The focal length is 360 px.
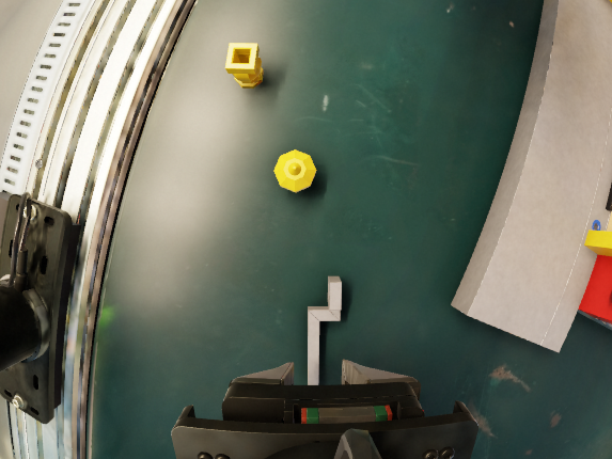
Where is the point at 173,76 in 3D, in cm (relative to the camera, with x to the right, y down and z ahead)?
(-10.1, -11.7, 24.2)

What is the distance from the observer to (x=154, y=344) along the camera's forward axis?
0.821 ft

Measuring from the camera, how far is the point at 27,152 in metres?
0.244

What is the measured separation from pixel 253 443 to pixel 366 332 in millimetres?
165

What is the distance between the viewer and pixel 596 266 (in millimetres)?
215

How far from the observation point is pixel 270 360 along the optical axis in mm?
251

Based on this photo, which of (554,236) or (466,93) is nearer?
(554,236)

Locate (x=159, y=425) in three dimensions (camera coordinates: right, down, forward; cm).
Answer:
(-12.5, 16.6, 25.3)

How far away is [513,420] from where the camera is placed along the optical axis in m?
0.254

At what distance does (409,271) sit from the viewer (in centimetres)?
24.8

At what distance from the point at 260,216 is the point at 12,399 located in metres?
0.301

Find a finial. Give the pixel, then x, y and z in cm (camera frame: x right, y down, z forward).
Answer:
[301,165], at (-0.3, -3.9, 21.7)

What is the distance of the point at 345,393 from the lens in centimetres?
11.8

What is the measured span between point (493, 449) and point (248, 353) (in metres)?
0.246

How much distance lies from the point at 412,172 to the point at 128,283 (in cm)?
22.8

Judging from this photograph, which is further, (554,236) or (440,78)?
(440,78)

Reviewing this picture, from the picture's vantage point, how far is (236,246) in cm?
24.7

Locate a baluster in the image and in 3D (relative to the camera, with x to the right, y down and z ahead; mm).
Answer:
(244, 72), at (-40, -102, 212)
